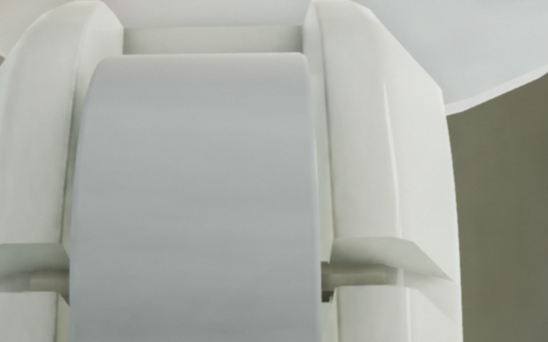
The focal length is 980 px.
Question: From the camera, how far is the tape roll at x=234, y=182?
A) 191 mm
B) 72 mm
C) 117 mm
Answer: B)

Question: Need depth of point x=124, y=310 from the camera.
A) 20 mm
B) 37 mm
C) 69 mm
Answer: C)

Question: So how far is the tape roll at x=234, y=182 from point x=398, y=291?
A) 41 mm
B) 19 mm
C) 88 mm
Answer: B)

